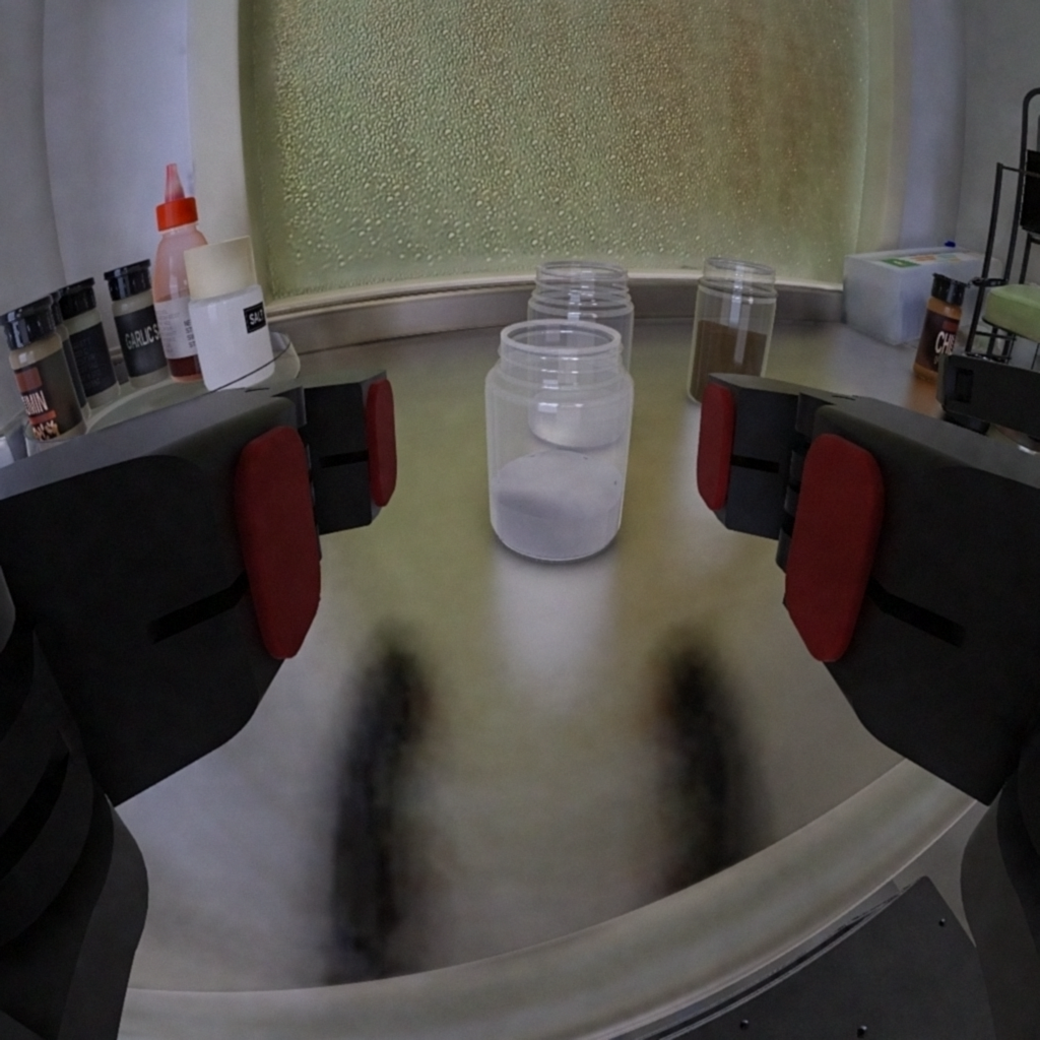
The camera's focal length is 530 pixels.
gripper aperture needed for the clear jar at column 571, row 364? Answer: 5.0 cm
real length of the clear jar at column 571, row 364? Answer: 9.1 cm
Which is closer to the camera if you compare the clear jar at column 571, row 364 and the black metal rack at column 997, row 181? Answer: the clear jar
